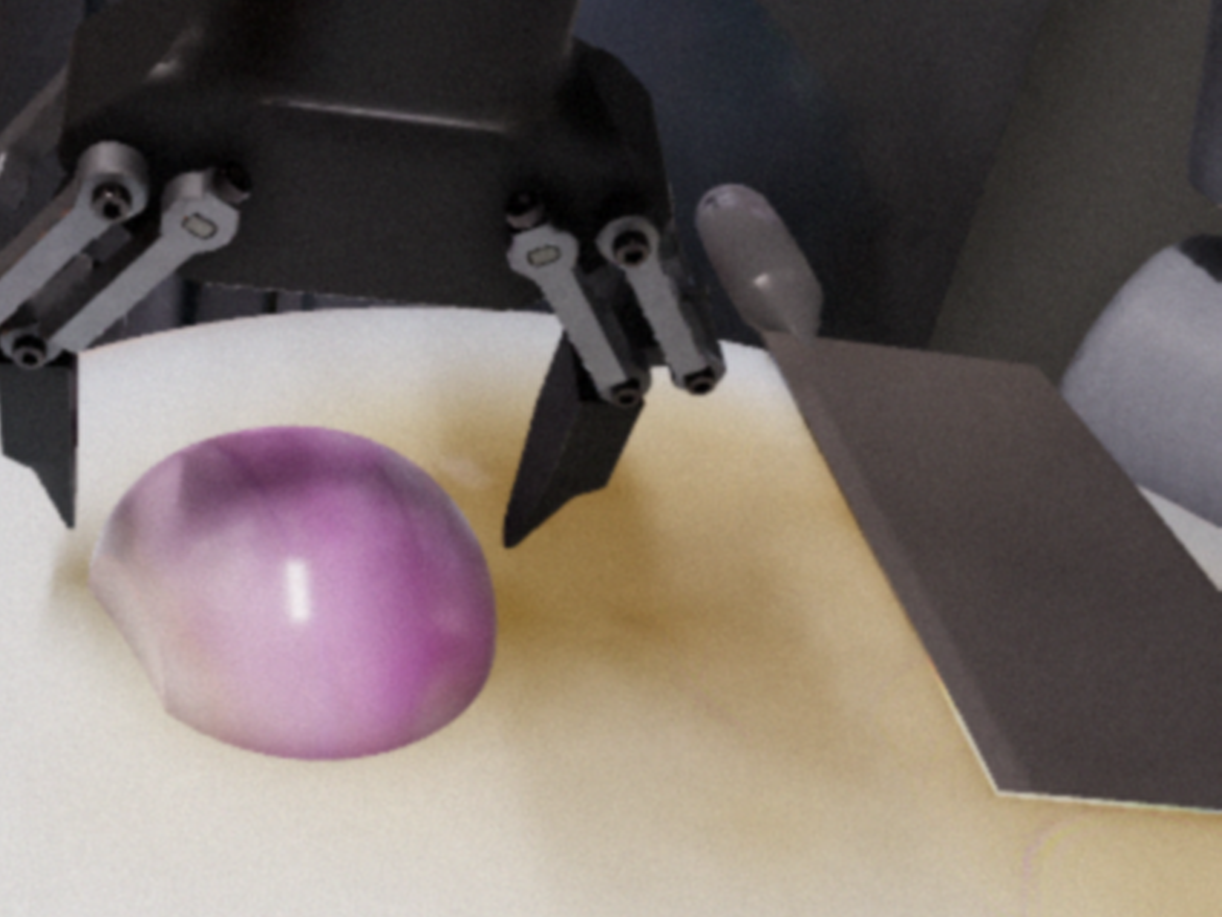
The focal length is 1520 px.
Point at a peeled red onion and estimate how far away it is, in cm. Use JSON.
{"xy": [234, 589], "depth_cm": 28.8}
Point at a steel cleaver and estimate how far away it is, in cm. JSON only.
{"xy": [1027, 658], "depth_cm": 35.7}
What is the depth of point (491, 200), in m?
0.232
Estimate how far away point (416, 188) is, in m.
0.229
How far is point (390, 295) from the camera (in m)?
0.247
